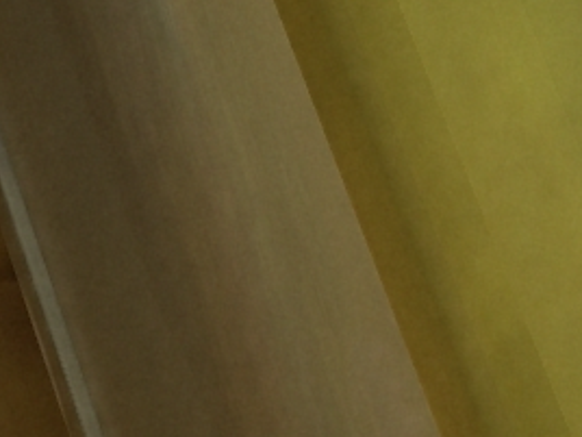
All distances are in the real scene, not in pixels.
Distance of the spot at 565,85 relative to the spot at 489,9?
0.8 cm

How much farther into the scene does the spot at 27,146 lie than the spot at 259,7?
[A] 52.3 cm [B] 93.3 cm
[A] 52.3 cm

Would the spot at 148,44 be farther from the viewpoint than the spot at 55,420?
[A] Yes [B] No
[B] No

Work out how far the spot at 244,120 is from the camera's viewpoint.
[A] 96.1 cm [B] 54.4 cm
[B] 54.4 cm

